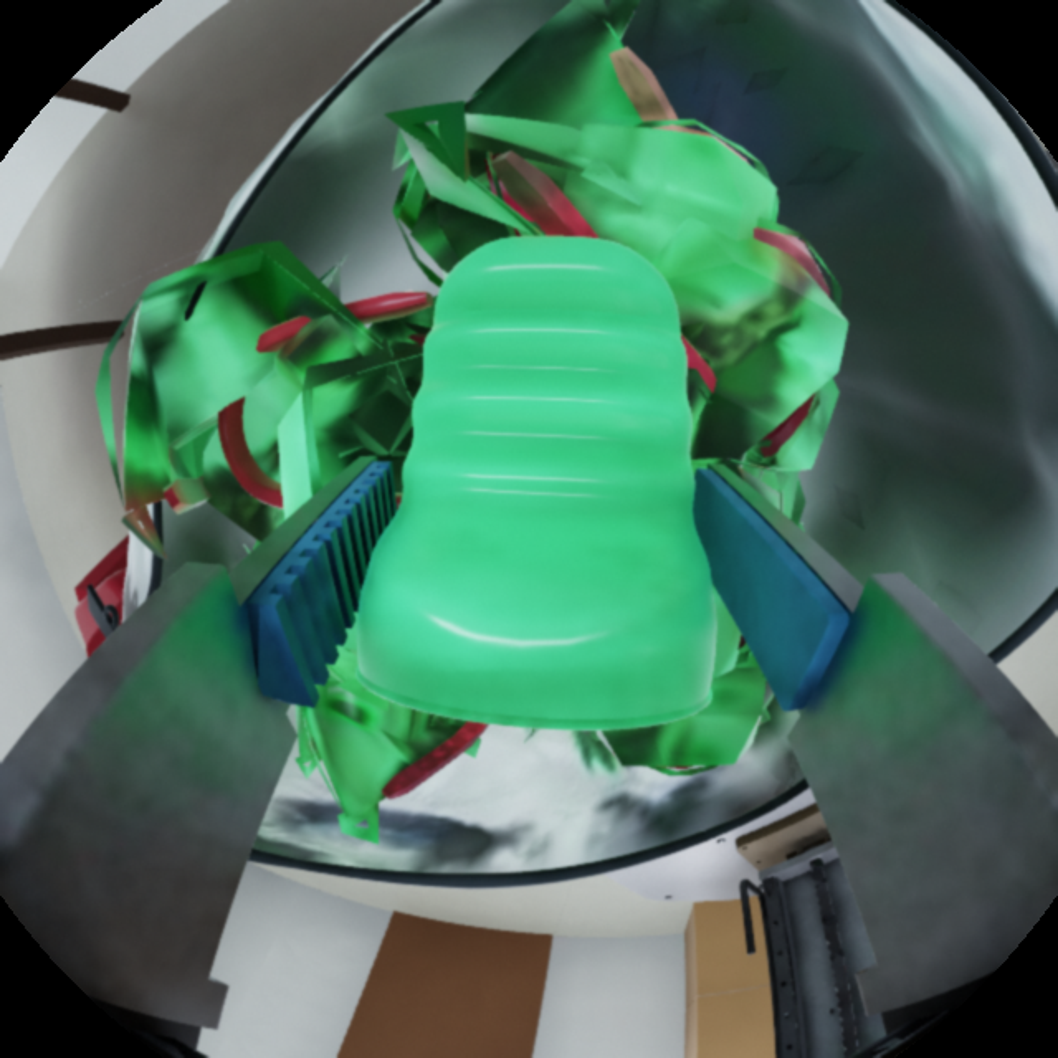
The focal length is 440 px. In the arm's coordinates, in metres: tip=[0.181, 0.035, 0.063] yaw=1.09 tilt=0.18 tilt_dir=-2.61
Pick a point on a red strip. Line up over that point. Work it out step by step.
Red strip: at (262, 483)
Spot straight below the gripper: (563, 450)
Offset right in the picture ≈ -0.091 m
Offset up in the picture ≈ -0.007 m
Picture right, in the arm's axes = (cos(yaw), sin(yaw)) = (cos(1.09), sin(1.09)) = (0.462, 0.887)
Picture up, in the arm's axes = (-sin(yaw), cos(yaw)) = (-0.887, 0.462)
Move = offset right × picture right + offset up × picture up = -0.091 × (0.462, 0.887) + (-0.007) × (-0.887, 0.462) = (-0.036, -0.084) m
New position = tip + move = (0.181, 0.035) + (-0.036, -0.084) = (0.145, -0.049) m
Length of the move = √((-0.036)² + (-0.084)²) = 0.091 m
Lined up before the move (within 0.02 m)? 0.091 ≥ 0.02, so no
